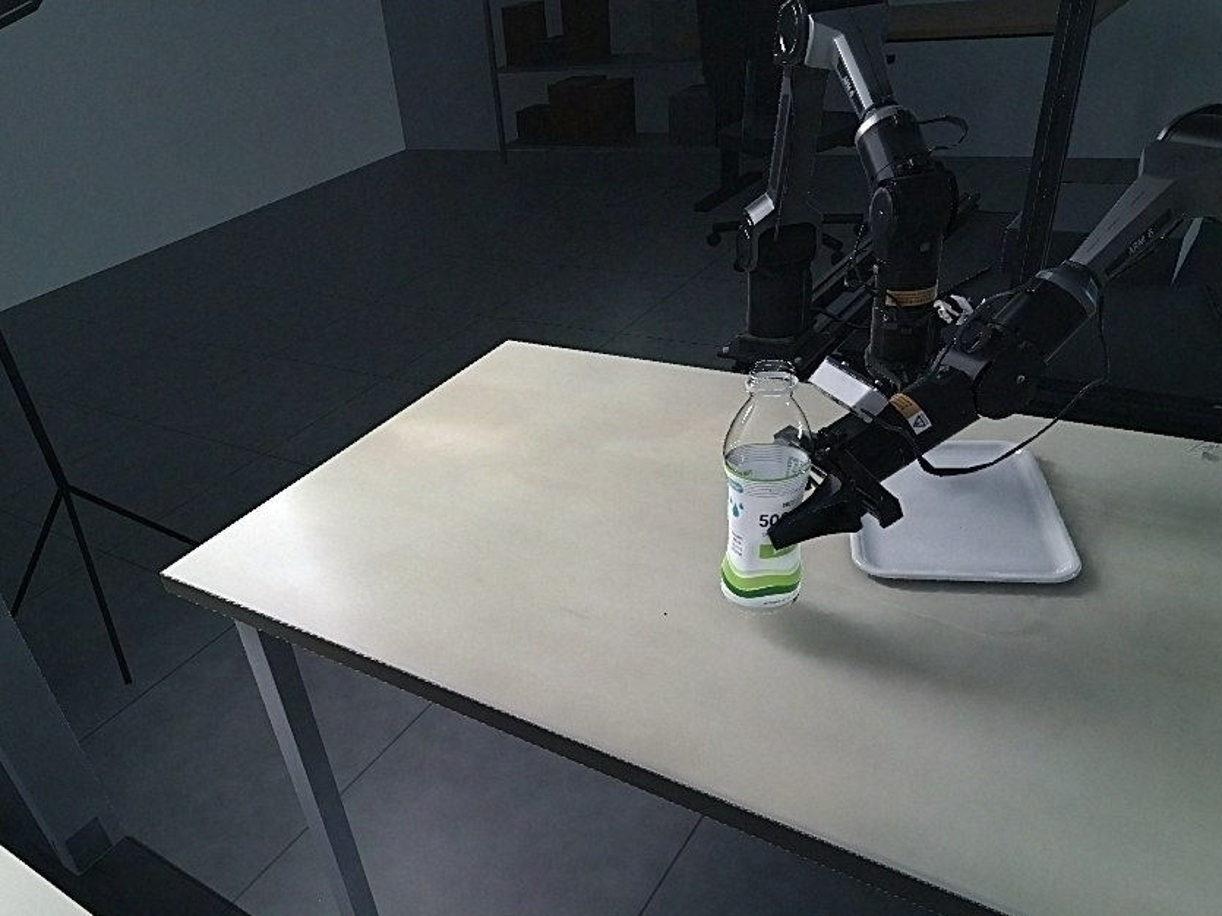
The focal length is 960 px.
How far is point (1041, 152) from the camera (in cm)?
106.6
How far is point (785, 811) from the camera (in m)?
0.702
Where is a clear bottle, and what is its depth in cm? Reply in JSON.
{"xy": [755, 438], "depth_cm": 77.1}
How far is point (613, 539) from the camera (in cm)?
102.4
